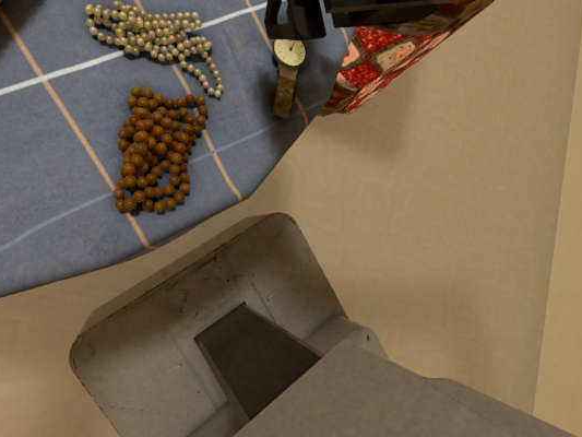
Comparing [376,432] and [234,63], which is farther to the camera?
[234,63]

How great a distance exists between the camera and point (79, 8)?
24.6 cm

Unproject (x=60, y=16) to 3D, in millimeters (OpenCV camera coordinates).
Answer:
(-172, -150, 240)

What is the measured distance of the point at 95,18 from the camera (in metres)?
0.245

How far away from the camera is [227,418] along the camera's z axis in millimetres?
616

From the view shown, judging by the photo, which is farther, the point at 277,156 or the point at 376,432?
the point at 277,156

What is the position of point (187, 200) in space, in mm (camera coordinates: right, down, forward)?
(-87, -15, 274)

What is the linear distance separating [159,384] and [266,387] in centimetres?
32.6

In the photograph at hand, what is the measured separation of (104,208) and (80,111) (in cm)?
7.4

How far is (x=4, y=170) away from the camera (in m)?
0.222

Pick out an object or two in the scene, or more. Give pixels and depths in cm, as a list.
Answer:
- wristwatch (291, 51): 31.1 cm
- brown bead necklace (149, 146): 24.5 cm
- pearl necklace (133, 23): 25.0 cm

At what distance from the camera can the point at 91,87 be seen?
24.8 cm

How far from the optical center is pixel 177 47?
10.53 inches

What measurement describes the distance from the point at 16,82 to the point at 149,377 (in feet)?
1.786

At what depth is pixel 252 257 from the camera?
700mm

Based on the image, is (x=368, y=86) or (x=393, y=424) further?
(x=368, y=86)

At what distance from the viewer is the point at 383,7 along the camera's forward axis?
196mm

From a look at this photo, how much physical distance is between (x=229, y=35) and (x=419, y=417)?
0.344 metres
